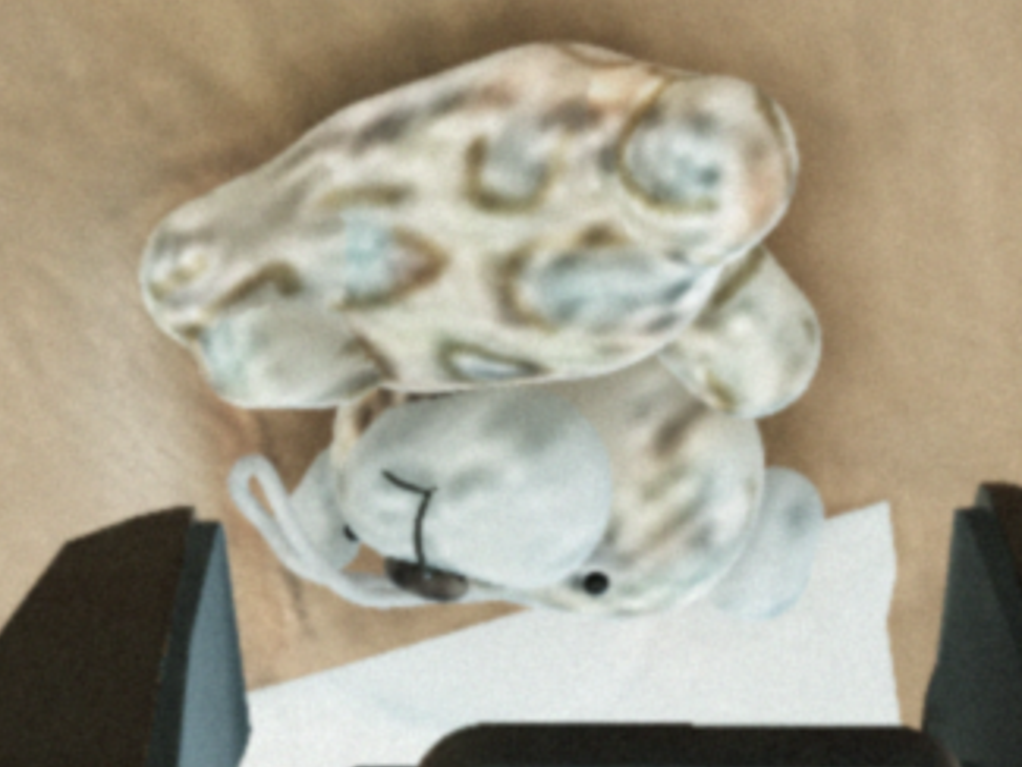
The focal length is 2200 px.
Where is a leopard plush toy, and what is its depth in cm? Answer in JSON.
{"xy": [614, 369], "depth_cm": 20.5}
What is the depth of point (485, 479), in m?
0.202
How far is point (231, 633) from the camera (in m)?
0.157
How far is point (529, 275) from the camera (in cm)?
19.2
